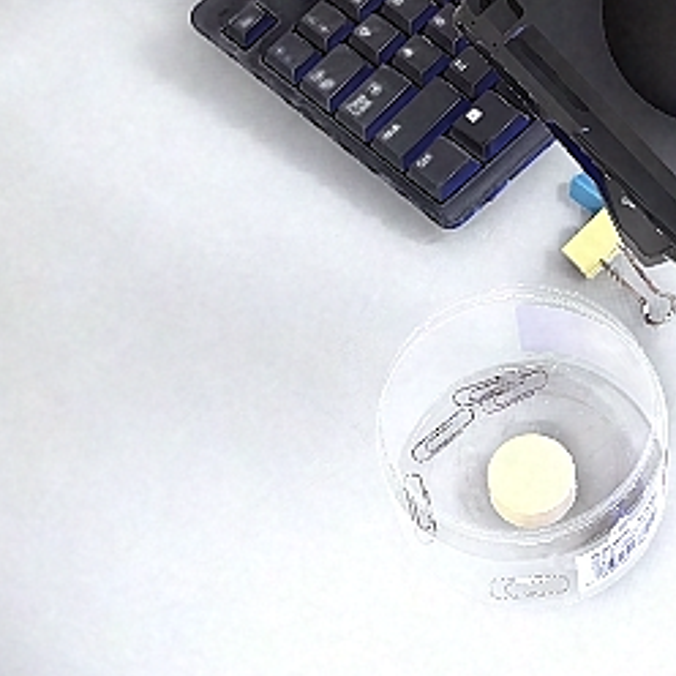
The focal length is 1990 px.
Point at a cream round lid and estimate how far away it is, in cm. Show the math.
Location: (546, 489)
Edge pixels: (487, 481), (574, 481)
Span in the image = 574 - 487 = 87 px
Real span: about 3.1 cm
Depth = focal length * real span / span in the image = 1990 * 3.1 / 87 = 70.9 cm
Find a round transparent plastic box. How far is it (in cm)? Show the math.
Location: (481, 336)
Edge pixels: (521, 283), (521, 609)
Span in the image = 609 - 283 = 326 px
Real span: about 11.5 cm
Depth = focal length * real span / span in the image = 1990 * 11.5 / 326 = 70.2 cm
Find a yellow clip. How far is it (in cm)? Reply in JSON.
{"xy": [595, 243], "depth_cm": 76.4}
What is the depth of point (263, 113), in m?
0.816
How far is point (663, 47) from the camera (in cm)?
51.2
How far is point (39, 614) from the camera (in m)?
0.725
